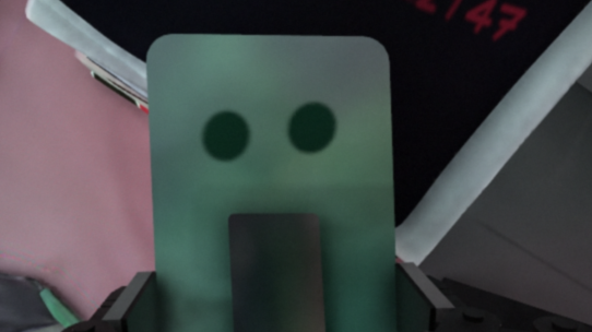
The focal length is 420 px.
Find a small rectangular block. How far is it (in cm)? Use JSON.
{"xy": [268, 255], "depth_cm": 13.6}
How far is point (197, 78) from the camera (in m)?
0.140
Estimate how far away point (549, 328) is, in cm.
9.7
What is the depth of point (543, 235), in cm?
89.4
